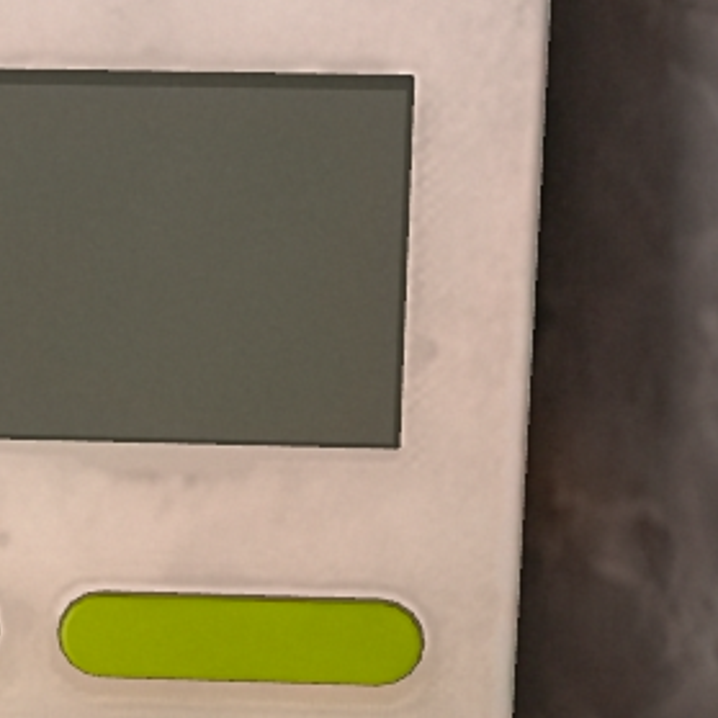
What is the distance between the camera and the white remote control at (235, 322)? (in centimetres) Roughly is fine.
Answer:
Approximately 13 centimetres.
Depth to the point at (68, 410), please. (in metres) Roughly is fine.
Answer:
Approximately 0.13 metres.
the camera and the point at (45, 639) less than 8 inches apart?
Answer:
Yep.
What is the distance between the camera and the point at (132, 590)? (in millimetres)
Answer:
Approximately 134 millimetres.
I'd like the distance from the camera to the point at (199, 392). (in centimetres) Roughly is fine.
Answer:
Approximately 13 centimetres.
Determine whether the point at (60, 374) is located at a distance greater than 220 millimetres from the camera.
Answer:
Nope.
